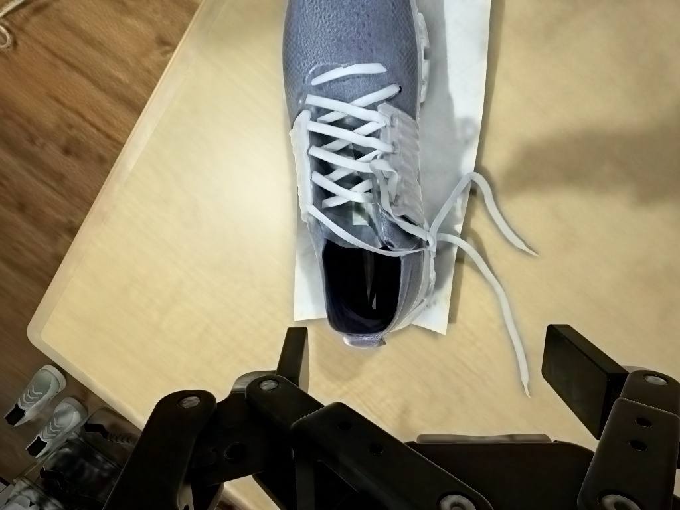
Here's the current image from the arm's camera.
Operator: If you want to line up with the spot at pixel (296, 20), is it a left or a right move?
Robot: left
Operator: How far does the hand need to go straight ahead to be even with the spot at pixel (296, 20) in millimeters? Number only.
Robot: 131
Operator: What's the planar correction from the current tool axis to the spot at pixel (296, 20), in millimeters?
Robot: left by 60 / up by 145
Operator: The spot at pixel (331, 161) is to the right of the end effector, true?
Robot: nope
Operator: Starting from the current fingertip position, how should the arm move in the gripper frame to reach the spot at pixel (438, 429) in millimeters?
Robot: right by 58 / down by 187 / forward by 192
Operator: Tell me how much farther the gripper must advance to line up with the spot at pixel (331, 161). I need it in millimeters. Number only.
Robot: 100
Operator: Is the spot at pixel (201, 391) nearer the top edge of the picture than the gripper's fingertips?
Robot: nope
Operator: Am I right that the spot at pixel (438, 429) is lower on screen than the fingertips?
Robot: yep
